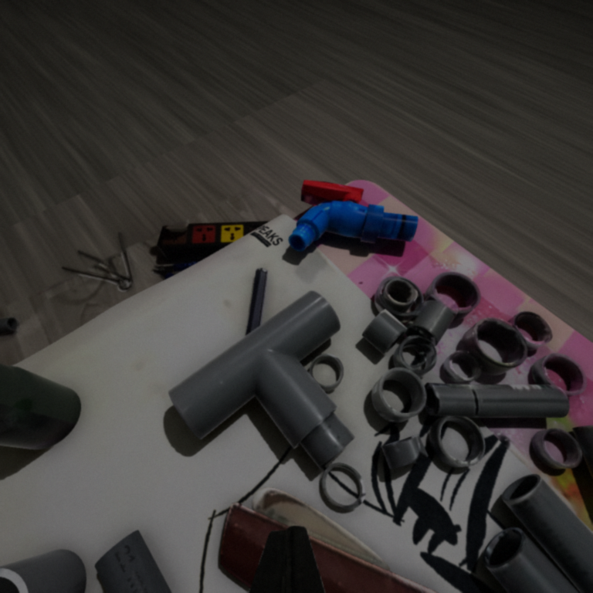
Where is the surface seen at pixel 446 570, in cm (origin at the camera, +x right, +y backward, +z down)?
(7.8, -16.5, 14.3)

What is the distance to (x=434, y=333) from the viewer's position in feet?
0.683

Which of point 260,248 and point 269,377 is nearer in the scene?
point 269,377

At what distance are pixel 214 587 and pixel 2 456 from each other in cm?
14.5

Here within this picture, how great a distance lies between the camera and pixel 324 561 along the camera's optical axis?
0.510 feet

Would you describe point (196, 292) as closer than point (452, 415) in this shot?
No

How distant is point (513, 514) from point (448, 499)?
0.036m

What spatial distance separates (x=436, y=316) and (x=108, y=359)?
0.744 feet

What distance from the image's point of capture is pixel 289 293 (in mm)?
248

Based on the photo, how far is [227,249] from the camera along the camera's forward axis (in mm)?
271

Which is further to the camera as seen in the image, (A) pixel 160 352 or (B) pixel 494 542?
(A) pixel 160 352

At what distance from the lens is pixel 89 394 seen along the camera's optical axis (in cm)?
20.6

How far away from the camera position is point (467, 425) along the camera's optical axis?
19.5 cm

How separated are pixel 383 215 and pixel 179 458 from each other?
0.225 m

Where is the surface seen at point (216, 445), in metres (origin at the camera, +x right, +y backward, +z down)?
(-0.049, -0.193, 0.091)

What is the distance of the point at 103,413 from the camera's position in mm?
201

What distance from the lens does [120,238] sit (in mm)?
633
